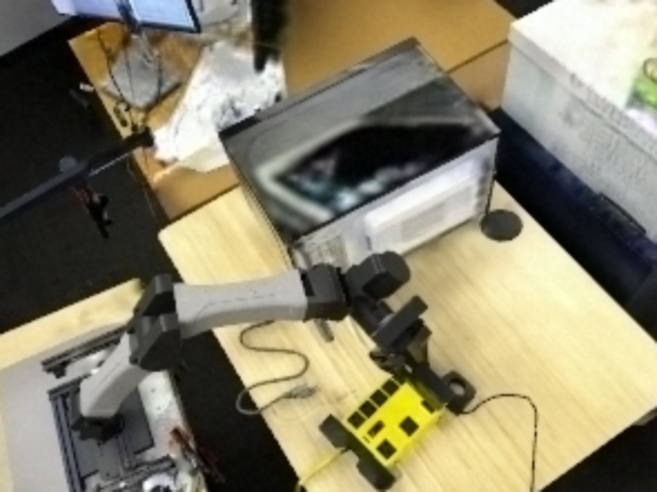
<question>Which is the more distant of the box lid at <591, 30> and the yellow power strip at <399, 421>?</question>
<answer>box lid</answer>
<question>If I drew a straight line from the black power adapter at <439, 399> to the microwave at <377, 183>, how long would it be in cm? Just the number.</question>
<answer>37.6</answer>
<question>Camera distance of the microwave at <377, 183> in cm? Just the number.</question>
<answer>99.4</answer>
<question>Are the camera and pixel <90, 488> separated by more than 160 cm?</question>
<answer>No</answer>
